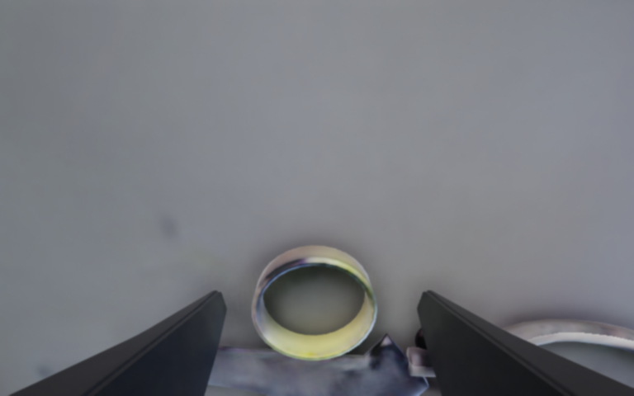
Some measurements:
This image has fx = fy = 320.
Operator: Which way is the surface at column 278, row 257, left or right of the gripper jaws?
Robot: Left.
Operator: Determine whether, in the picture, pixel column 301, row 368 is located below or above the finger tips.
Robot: Below.
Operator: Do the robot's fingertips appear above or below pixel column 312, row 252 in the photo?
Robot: Below.
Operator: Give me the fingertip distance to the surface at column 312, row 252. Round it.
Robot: Approx. 2 centimetres.
